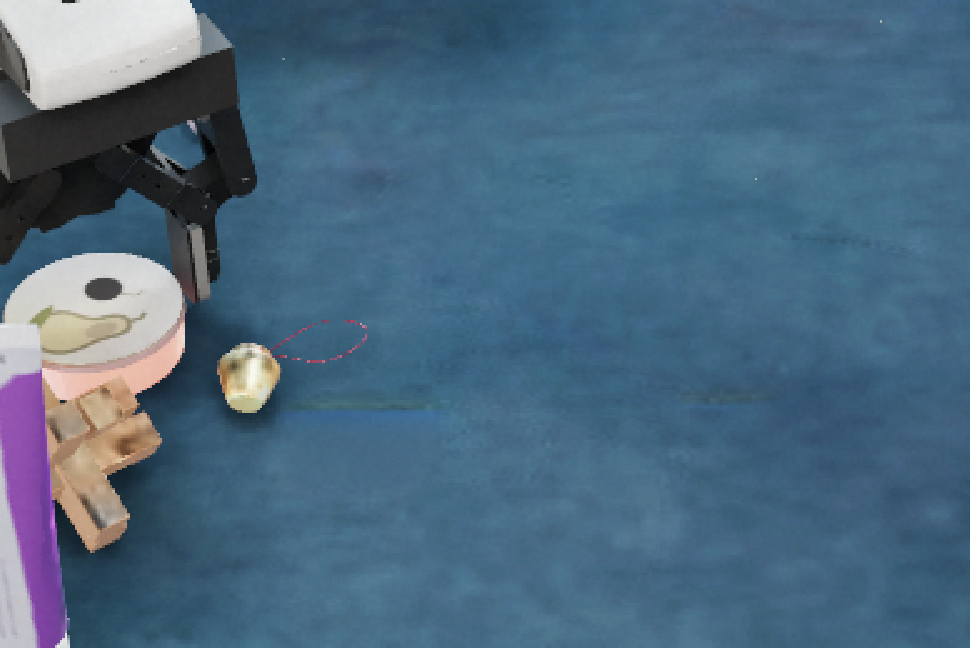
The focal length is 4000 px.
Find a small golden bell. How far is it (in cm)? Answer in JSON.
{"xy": [256, 376], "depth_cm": 153.7}
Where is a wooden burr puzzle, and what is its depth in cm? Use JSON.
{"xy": [93, 436], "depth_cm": 148.6}
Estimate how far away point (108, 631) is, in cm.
146.5
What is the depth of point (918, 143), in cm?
163.1
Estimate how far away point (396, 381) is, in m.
1.55
